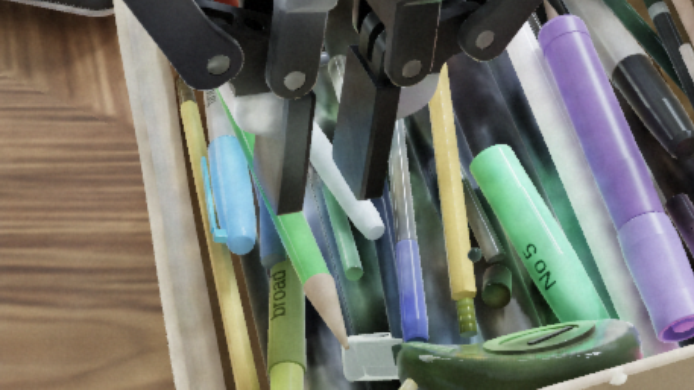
Please work out how wide the purple marker at (634, 179) is. (Unit: cm)
1.6
Which is more close to camera, the yellow-green highlighter at (290, 319) or the marker at (220, 128)?
yellow-green highlighter
Can you tell how far the purple marker at (634, 179) is from the camera in cm?
34.7
